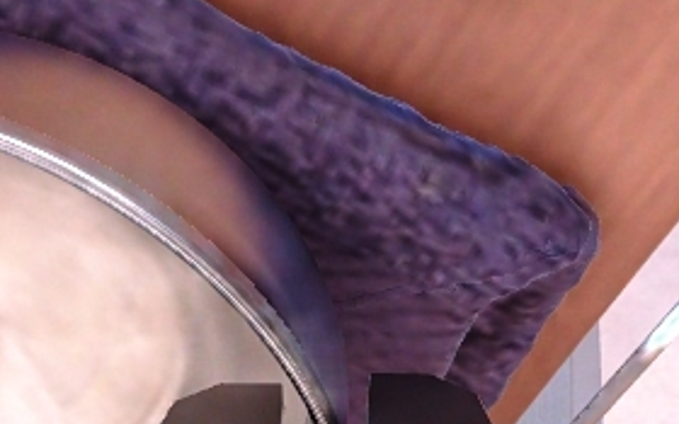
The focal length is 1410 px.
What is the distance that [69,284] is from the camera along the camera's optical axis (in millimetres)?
170

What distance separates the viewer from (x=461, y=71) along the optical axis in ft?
0.549

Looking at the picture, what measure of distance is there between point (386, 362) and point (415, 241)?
1.9 cm

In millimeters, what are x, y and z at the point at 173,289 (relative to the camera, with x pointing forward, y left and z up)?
(168, 20, -9)

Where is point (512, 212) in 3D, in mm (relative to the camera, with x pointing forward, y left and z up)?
(160, -20, 0)

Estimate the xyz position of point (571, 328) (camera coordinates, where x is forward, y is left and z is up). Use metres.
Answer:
(0.185, -0.030, -0.015)

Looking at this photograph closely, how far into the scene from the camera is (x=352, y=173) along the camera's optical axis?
6.22 inches

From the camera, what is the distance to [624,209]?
0.175m

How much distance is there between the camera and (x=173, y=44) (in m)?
0.154

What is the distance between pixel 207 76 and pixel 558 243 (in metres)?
0.044

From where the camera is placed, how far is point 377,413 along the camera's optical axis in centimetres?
14.3

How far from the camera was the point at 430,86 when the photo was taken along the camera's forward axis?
169mm

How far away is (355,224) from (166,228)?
0.038 metres

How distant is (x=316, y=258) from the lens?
16.5 cm

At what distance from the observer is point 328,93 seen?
6.23 inches
